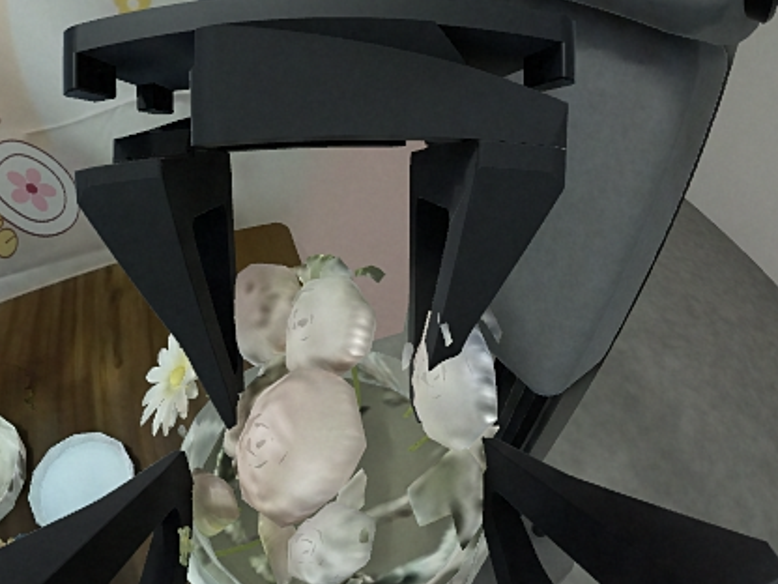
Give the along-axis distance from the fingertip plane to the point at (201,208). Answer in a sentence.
The point at (201,208) is 17mm ahead.

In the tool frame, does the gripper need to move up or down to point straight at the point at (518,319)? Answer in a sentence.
For pointing at the point at (518,319), the required vertical shift in the gripper's own frame is down.

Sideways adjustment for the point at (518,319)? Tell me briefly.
Roughly 139mm right.

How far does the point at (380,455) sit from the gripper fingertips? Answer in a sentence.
It measures 25mm.

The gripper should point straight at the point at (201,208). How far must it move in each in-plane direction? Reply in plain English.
28mm left and 60mm up to line up with the point at (201,208).

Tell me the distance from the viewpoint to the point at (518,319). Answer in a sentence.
The point at (518,319) sits about 331mm away.

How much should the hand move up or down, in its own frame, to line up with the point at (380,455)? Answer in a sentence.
For the arm to point straight at the point at (380,455), its up/down shift in the gripper's frame is 12mm down.

